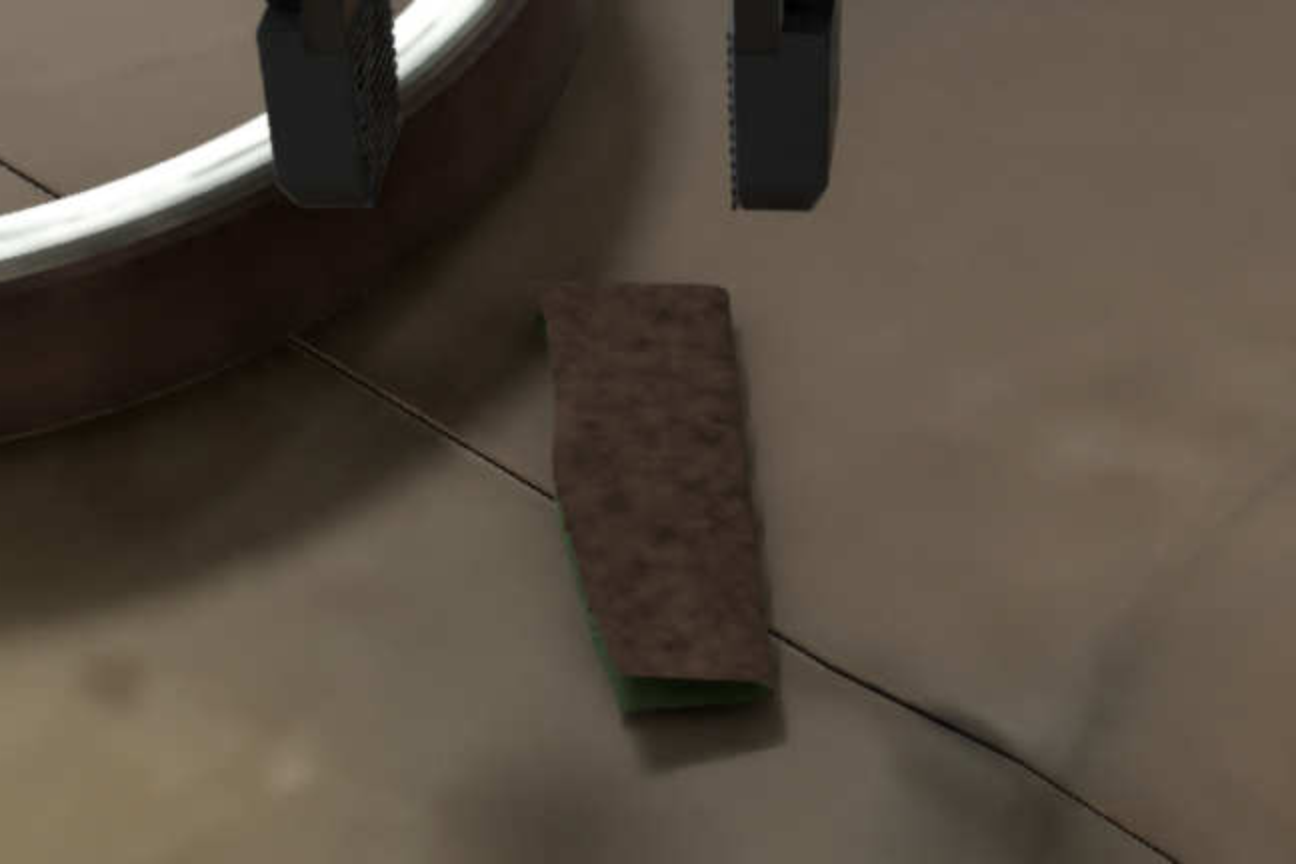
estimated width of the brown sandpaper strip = 0.8 in
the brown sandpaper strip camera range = 13.4 in
